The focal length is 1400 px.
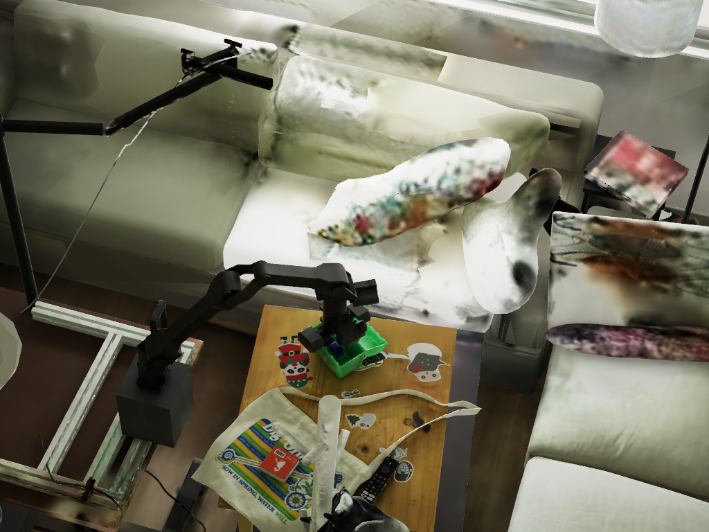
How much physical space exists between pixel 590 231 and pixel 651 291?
27.1cm

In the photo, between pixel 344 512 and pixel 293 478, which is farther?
pixel 293 478

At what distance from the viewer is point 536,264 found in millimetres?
4207

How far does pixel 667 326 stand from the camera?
420.4 cm

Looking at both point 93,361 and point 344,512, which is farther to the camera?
point 93,361

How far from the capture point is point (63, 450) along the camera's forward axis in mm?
3507

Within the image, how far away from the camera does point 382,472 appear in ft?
10.718

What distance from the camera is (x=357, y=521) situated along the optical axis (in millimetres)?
2676

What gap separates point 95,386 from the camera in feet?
11.920

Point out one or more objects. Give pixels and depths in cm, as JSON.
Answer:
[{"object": "purple cushion", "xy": [633, 337], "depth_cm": 416.5}, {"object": "red white slab", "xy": [639, 183], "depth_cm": 441.2}, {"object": "black remote", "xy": [383, 472], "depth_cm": 326.7}, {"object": "white pillow", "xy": [500, 246], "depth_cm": 419.0}, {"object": "flowered pillow", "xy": [361, 200], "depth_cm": 439.5}]

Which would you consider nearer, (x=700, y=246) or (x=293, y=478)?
(x=293, y=478)

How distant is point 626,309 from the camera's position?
419.1 cm

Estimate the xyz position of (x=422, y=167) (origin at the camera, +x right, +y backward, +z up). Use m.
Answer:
(0.211, -4.379, 0.306)

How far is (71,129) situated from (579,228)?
5.076 ft

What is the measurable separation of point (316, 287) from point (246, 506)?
530 mm

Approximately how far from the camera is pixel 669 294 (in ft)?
13.702

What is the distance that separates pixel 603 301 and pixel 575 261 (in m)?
0.159

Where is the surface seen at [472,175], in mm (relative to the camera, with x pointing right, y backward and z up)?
(367, -4356, 281)
